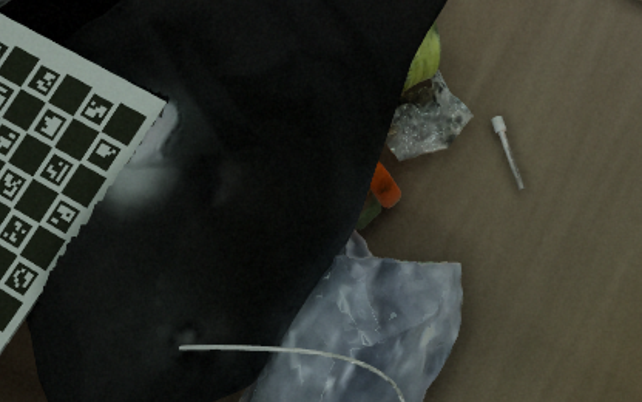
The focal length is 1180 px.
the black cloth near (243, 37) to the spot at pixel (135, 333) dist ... 7 in
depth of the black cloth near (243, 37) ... 28 in
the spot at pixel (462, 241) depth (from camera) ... 32 in
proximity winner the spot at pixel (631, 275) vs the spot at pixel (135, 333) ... The spot at pixel (135, 333)
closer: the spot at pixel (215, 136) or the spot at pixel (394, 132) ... The spot at pixel (215, 136)
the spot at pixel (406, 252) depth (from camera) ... 32 in
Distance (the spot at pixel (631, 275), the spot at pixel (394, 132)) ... 8 in
